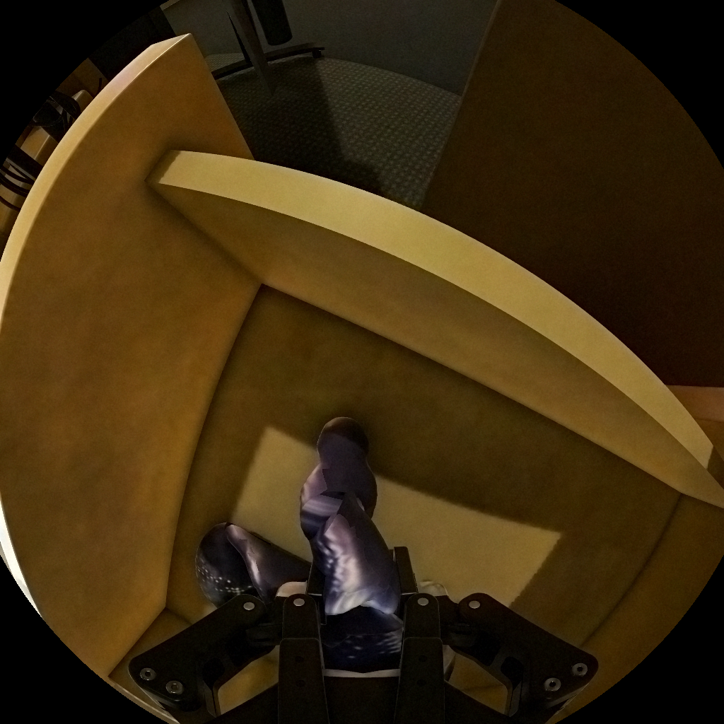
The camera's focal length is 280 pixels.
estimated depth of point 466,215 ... 8.9 in
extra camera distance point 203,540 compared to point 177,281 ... 1.7 in
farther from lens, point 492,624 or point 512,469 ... point 512,469
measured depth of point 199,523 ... 6.0 in
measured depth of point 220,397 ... 6.1 in
